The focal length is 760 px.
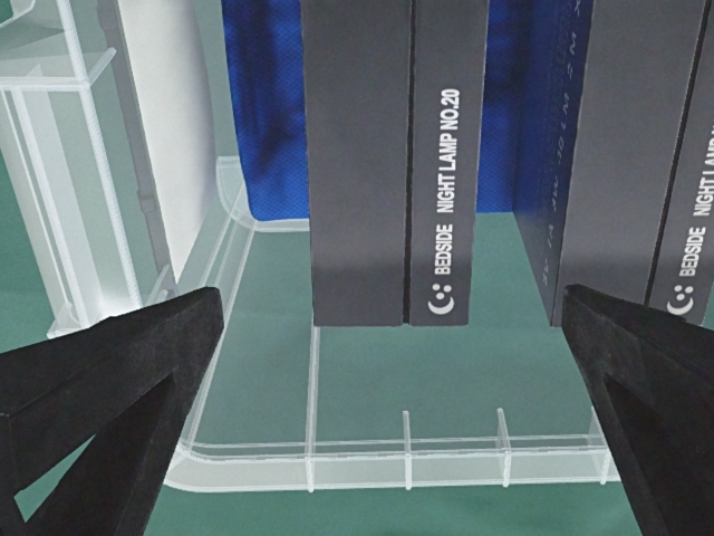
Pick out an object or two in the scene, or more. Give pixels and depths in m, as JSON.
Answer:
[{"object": "dark grey box", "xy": [368, 76], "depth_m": 0.216}]

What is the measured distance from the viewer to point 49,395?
101 millimetres

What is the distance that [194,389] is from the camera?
6.13 inches

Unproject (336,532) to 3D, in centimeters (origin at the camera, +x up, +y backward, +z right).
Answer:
(-17.1, -49.7, -1.3)

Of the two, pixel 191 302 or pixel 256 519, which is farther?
pixel 256 519

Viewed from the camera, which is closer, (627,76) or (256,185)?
(627,76)

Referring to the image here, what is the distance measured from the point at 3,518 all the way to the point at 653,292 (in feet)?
0.692

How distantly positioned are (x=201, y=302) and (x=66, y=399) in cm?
5.3

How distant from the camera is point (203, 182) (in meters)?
0.255

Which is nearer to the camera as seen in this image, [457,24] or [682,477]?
[682,477]

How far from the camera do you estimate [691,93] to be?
0.214 m

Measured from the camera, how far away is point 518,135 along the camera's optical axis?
0.315 meters

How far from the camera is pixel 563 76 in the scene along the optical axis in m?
0.234

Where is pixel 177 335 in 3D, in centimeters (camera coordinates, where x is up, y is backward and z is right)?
(-1.3, -14.4, -3.4)

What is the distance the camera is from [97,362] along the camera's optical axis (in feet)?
0.374

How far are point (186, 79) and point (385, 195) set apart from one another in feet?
0.229

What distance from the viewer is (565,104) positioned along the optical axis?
0.233 meters
